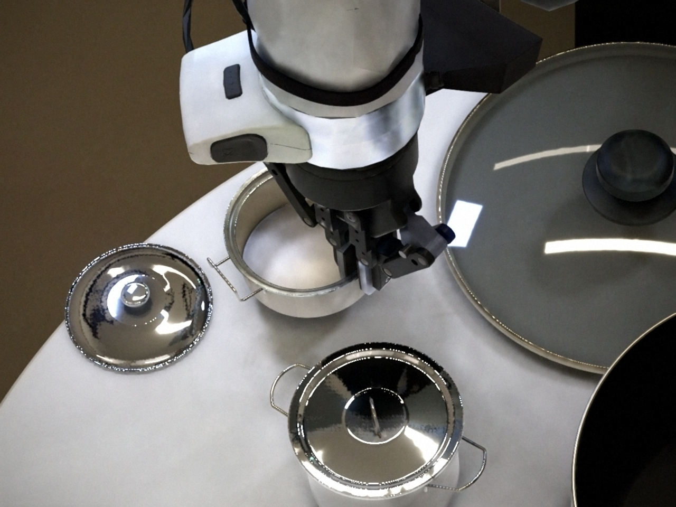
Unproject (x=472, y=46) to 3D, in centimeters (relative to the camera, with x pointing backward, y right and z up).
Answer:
(-131.3, 7.3, 11.2)

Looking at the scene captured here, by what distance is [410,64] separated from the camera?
124.2cm

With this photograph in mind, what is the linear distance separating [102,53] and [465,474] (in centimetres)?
118.8

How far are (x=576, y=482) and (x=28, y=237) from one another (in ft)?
3.80

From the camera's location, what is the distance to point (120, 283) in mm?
1503

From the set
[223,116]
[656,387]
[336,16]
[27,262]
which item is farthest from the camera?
[27,262]

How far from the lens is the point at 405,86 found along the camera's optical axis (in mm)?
1246

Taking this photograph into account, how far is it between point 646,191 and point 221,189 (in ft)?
0.90

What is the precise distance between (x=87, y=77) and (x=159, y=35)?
89 mm

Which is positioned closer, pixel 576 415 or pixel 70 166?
pixel 576 415

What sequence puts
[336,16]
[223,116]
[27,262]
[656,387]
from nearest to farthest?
1. [336,16]
2. [223,116]
3. [656,387]
4. [27,262]

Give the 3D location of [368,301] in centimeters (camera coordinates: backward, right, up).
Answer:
(-149.3, 1.9, -2.9)

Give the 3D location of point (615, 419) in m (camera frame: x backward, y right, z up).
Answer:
(-1.390, 0.159, -0.095)

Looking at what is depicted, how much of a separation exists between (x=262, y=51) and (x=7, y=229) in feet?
3.95

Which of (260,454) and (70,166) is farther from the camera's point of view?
(70,166)

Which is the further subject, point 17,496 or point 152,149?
point 152,149

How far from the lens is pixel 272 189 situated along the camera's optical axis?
1.50 metres

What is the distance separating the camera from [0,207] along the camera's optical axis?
2.43 m

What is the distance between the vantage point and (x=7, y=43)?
253.4cm

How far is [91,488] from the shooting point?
144.0 cm

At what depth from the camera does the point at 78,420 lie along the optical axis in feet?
4.81

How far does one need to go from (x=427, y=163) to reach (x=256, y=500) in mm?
257

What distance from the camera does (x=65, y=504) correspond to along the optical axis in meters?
1.44
